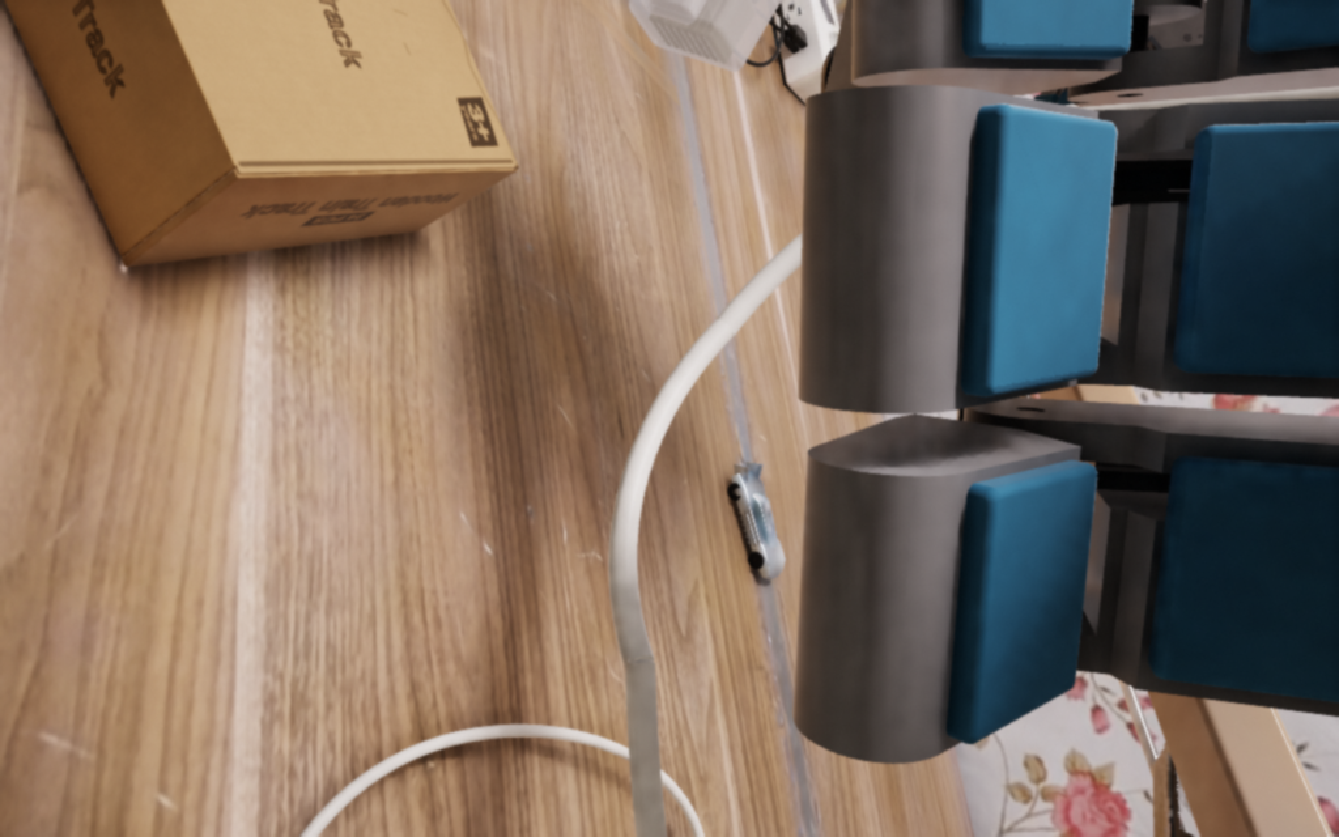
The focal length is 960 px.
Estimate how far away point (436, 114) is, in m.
0.375
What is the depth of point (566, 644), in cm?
44.2
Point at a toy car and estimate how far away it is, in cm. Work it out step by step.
Pixel: (768, 561)
Opposite edges: (742, 465), (768, 579)
Size in the image = sqrt((768 - 742)**2 + (579 - 465)**2) = 117 px
Actual size ~ 7.2 cm
Depth = focal length * actual size / size in the image = 960 * 7.2 / 117 = 59.1 cm
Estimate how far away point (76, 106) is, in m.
0.311
